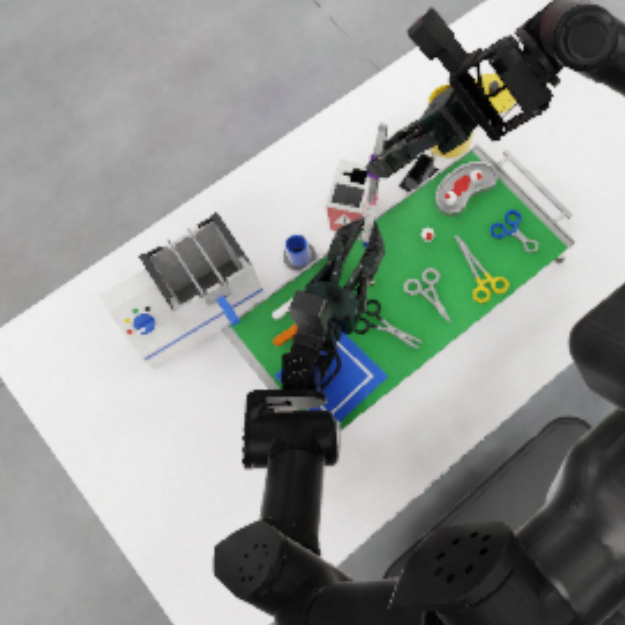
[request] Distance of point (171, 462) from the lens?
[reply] 4.1 feet
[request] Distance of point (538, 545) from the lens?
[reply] 2.0 feet
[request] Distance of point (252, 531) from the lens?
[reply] 2.9 feet
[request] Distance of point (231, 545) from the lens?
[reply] 3.0 feet
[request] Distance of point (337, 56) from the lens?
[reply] 8.2 feet
